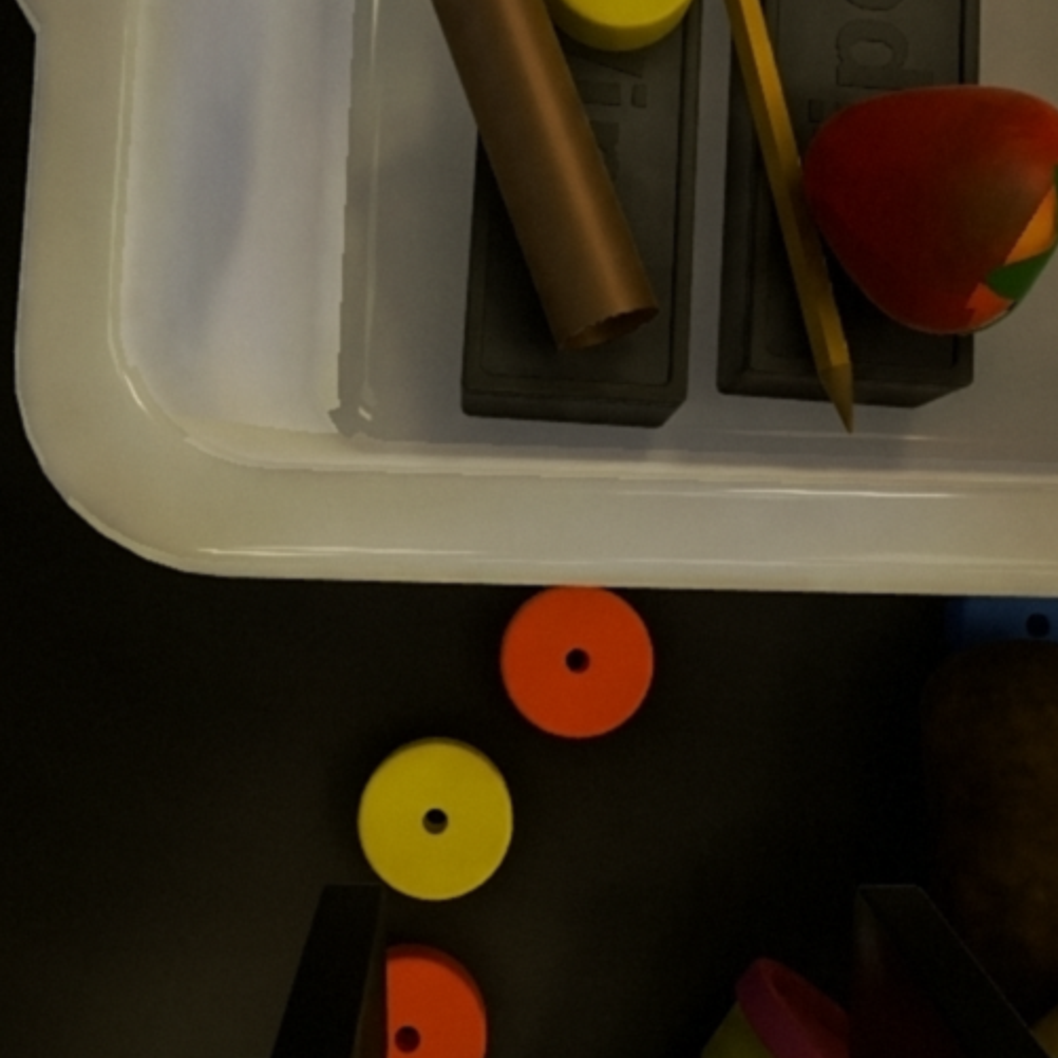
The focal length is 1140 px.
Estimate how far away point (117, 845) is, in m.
0.26
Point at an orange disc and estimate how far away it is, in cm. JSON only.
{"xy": [529, 638], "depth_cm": 25.2}
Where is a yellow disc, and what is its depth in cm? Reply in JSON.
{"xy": [421, 868], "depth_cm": 24.7}
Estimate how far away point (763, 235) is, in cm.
24.0
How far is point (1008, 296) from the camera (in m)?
0.21
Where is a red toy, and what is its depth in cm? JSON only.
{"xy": [896, 210], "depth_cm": 20.8}
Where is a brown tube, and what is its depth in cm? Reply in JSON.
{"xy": [476, 11], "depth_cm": 22.2}
